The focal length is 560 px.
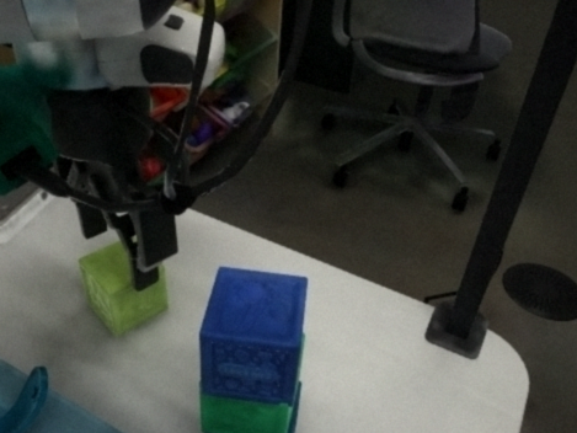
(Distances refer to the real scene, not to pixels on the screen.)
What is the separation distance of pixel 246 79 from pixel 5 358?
5.325 ft

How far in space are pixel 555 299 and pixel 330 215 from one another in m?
0.658

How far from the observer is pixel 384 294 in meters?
0.541

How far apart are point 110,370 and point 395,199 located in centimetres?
145.9

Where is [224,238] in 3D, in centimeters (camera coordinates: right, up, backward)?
(-6.8, -2.3, -59.0)

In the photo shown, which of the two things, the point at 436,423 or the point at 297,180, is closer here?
the point at 436,423

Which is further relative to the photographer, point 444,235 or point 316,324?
point 444,235

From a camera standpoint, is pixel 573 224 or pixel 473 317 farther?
pixel 573 224

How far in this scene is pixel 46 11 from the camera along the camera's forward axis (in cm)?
21.7

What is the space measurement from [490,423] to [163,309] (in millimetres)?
287

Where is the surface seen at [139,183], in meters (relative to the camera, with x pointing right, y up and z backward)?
(-0.102, 0.022, -0.377)

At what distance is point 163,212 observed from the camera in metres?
0.375

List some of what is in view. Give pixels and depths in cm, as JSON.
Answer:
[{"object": "chair", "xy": [453, 48], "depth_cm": 165.8}, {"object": "blue utensil", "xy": [20, 417], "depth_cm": 30.1}, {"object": "dark blue block", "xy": [262, 316], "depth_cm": 30.3}]

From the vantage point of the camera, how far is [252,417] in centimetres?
33.2

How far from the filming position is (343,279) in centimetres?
55.3

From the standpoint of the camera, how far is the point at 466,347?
1.612 ft

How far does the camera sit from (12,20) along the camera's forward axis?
0.218 meters

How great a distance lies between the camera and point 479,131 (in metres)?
1.991
